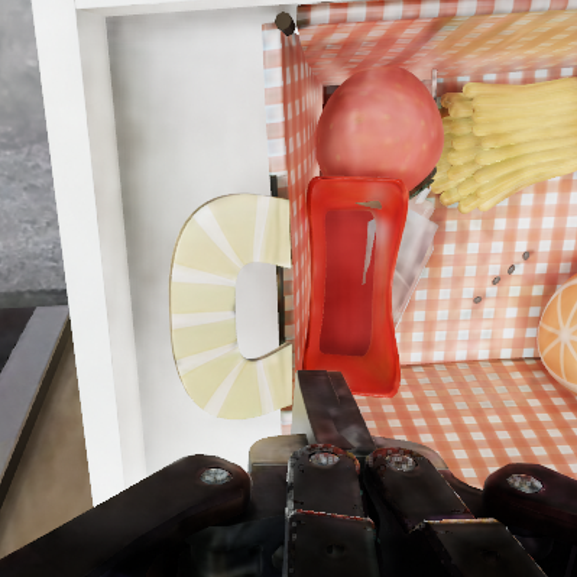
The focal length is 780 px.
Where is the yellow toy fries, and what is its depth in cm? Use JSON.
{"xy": [492, 120], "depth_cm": 31.2}
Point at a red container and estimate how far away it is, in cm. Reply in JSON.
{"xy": [366, 326], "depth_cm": 33.4}
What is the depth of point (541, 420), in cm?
33.0
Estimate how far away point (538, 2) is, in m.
0.23
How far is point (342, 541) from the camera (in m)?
0.10
